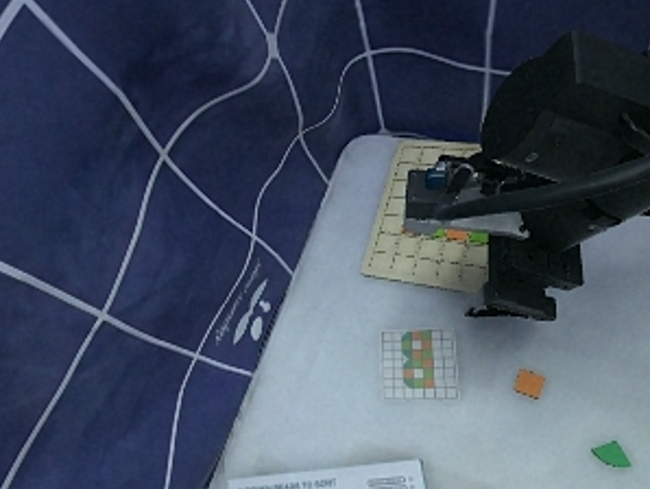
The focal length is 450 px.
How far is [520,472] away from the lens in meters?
0.467

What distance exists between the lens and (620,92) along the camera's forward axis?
241mm

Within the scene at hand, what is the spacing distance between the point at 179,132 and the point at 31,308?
0.203m

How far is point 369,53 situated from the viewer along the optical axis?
0.609 m

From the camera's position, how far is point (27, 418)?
29.5 centimetres

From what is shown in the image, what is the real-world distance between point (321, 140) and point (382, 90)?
11.4cm

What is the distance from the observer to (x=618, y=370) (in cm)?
49.6

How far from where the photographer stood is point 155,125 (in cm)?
38.1

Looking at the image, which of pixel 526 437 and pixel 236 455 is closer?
pixel 526 437

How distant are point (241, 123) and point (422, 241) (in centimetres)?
28.8

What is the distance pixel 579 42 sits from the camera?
0.247 metres

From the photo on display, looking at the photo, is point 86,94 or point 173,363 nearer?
point 86,94

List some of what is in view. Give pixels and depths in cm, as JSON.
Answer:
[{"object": "pattern card", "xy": [413, 374], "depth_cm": 53.9}]

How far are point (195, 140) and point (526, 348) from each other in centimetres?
42.5

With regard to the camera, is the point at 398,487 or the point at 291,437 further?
the point at 291,437

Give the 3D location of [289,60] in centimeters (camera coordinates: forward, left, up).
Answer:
(46.8, 3.9, 17.9)

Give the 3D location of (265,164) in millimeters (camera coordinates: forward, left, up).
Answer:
(539, 73, 90)

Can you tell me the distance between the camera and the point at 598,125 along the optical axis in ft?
0.846
